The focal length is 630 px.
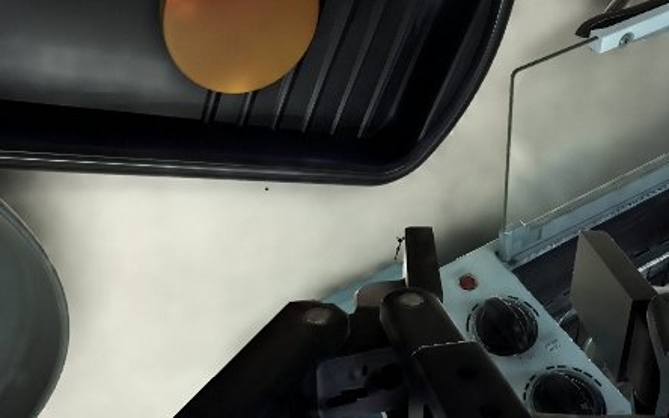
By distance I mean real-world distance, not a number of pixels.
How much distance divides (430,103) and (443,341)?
228mm

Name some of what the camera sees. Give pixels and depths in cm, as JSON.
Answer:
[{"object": "toy burger patty", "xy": [262, 17], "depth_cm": 26.8}]

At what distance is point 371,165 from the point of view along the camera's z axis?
1.072ft

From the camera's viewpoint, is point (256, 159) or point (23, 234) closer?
point (23, 234)

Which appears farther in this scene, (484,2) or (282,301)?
(282,301)

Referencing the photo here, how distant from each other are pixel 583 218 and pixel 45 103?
12.93 inches

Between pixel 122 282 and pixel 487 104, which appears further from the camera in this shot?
pixel 487 104

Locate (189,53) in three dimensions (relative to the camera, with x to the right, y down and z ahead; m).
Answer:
(-0.061, -0.065, 0.264)

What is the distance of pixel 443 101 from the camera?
1.052 ft

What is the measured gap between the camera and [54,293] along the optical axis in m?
0.28

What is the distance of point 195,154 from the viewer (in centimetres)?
27.8

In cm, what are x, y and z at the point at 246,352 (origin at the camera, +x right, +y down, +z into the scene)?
(-1.5, 2.4, 10.8)

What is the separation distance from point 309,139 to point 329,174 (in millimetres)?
25

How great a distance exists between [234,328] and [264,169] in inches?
5.70

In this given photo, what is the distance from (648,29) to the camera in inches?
12.66

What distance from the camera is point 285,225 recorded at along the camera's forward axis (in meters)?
0.36

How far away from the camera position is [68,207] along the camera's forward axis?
0.984 ft

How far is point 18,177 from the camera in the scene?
281 millimetres
